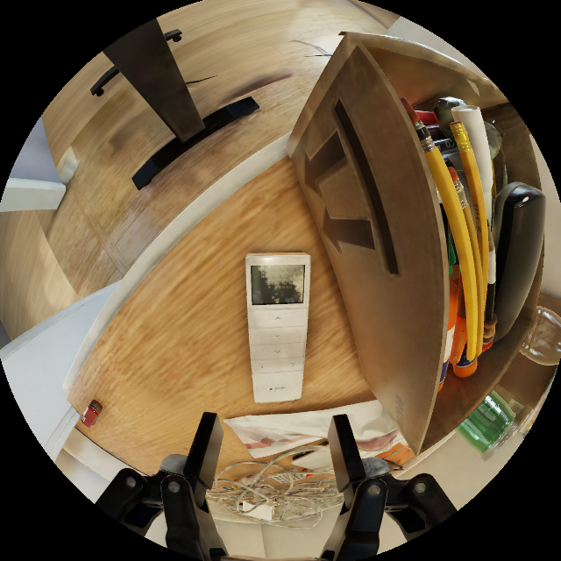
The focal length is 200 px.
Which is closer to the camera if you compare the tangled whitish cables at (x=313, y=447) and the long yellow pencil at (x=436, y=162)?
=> long yellow pencil
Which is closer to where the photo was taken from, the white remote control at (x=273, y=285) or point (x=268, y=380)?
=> white remote control at (x=273, y=285)
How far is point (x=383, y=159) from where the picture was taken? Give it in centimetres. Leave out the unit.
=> 4.1
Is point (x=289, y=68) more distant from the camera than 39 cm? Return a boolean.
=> True
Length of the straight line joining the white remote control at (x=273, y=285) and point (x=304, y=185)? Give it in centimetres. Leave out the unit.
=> 6.9
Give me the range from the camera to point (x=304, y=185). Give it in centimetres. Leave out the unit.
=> 11.9
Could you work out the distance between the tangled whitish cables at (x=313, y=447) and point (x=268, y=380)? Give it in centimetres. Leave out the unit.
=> 15.7
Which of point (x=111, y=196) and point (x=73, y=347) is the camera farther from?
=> point (x=111, y=196)
